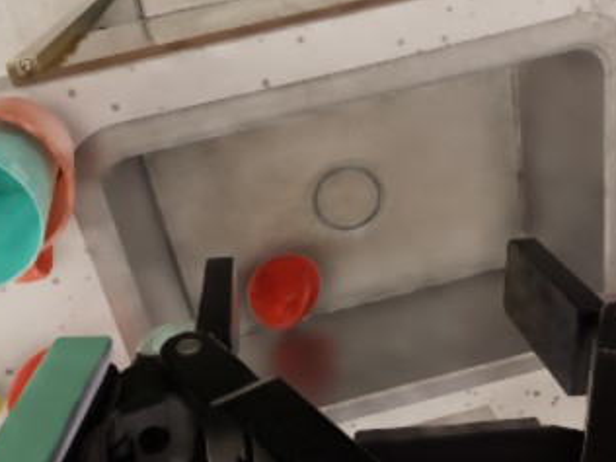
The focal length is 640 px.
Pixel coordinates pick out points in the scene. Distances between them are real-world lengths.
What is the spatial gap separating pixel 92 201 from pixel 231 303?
0.15 m

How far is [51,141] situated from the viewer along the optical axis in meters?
0.21

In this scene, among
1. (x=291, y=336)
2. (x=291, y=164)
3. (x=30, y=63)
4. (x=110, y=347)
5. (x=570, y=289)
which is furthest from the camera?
(x=291, y=336)

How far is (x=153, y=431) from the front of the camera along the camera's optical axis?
12.2 centimetres

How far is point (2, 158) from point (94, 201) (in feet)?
0.25

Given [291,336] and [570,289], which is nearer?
[570,289]

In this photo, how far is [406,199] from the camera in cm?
37.2

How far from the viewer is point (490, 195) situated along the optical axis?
1.249ft

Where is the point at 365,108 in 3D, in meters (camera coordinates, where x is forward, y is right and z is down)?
(0.342, 0.031, -0.067)

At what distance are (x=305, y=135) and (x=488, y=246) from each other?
13.8cm

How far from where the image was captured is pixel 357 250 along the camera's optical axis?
0.38 meters

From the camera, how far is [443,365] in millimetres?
352

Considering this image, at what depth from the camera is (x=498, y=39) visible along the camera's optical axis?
0.27m

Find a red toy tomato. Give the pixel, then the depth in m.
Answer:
(297, 289), 0.345 m

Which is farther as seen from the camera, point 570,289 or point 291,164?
point 291,164

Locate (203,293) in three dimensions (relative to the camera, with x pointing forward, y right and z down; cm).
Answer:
(14.2, -2.3, 1.3)

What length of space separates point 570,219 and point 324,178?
132 millimetres

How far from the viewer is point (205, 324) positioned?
0.426 feet
